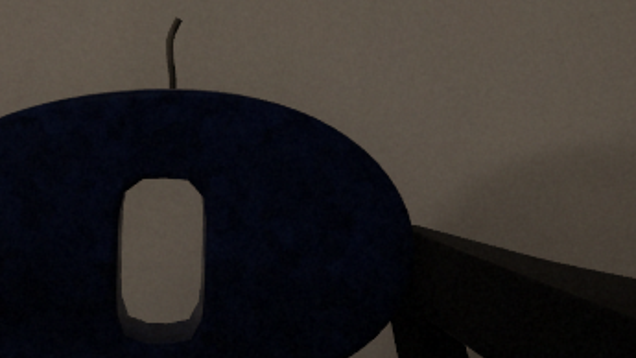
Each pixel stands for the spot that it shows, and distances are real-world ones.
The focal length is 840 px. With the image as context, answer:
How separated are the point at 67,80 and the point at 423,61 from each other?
8.2 centimetres

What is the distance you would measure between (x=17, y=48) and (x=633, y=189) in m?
0.143

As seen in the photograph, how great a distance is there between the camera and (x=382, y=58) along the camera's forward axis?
0.197m

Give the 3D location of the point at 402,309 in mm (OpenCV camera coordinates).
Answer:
(11, 17, 115)

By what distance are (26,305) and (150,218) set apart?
8.5 cm

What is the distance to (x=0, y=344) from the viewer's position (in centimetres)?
10.0

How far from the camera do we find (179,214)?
0.185 m

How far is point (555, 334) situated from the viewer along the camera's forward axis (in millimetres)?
72

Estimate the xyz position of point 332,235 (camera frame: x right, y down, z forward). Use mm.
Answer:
(2, 7, 105)

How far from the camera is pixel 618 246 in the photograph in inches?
7.80

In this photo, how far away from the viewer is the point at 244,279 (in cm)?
10.4

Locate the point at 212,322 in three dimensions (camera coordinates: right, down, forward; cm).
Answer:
(-1.3, 1.8, 10.4)

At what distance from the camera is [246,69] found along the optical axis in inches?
7.56

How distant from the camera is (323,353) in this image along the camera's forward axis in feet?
0.351

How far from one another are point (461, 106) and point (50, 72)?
9.4 centimetres

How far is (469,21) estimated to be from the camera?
0.659 feet
